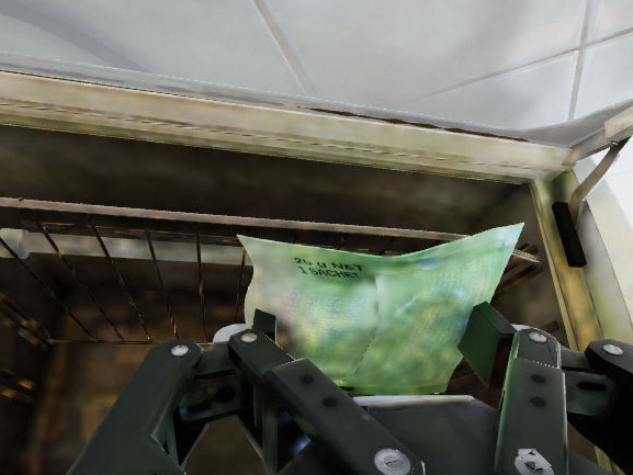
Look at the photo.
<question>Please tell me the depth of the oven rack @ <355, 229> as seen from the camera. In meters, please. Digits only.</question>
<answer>0.164</answer>
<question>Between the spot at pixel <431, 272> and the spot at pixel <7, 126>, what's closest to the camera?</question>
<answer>spot at pixel <431, 272></answer>
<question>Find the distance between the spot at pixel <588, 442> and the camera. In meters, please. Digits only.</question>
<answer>0.153</answer>
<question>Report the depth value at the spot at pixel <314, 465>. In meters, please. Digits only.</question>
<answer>0.077</answer>
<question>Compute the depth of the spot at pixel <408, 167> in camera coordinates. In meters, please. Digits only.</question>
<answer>0.186</answer>
